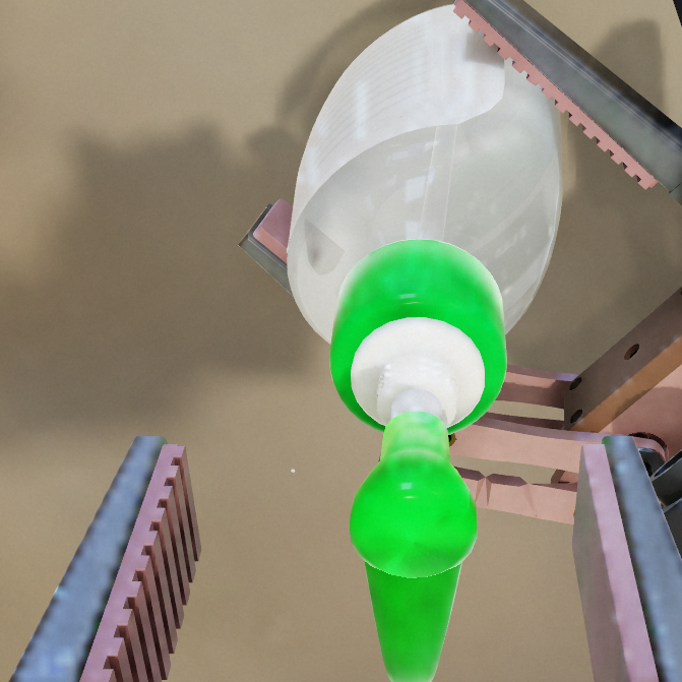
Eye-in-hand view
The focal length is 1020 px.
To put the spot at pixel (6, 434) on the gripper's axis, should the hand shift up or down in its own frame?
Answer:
Down
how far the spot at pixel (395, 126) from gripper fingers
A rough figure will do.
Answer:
~7 centimetres
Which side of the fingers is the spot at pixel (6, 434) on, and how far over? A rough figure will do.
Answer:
Left by 15 centimetres
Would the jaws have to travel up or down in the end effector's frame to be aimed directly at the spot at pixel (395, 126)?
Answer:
Up
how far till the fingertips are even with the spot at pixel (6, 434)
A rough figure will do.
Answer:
~19 centimetres
